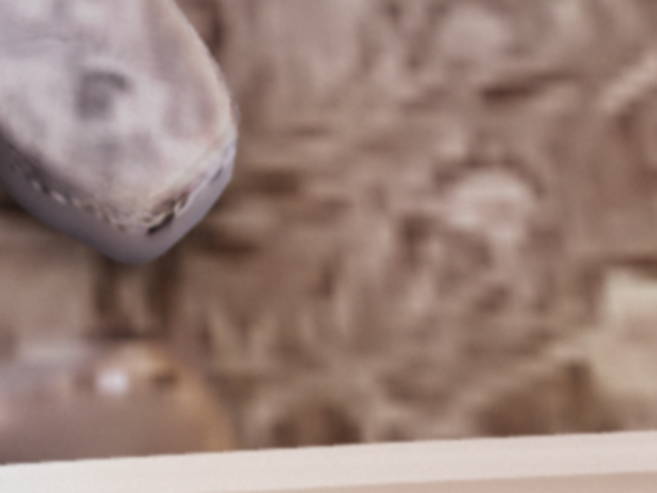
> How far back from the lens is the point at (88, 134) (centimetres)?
The camera is 49.9cm from the point at (88, 134).
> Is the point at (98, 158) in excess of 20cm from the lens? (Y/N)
Y
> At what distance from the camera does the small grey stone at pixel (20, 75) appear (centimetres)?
Close to 50.1cm.
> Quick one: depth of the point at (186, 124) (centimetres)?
50.0cm, roughly.
